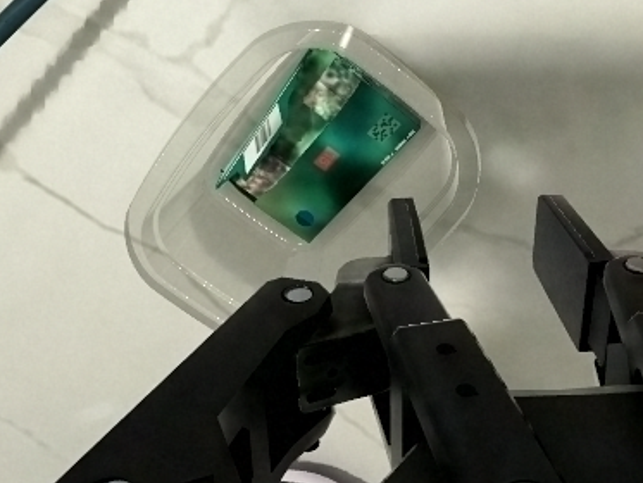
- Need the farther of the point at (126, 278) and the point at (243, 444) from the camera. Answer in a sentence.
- The point at (126, 278) is further.
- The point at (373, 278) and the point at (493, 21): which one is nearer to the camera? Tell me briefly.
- Should be the point at (373, 278).
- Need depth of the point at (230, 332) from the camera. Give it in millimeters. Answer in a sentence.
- I'd say 110 millimetres.
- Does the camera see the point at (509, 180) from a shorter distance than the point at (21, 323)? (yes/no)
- yes
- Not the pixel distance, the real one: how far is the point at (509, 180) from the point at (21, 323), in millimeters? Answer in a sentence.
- They're about 314 millimetres apart.
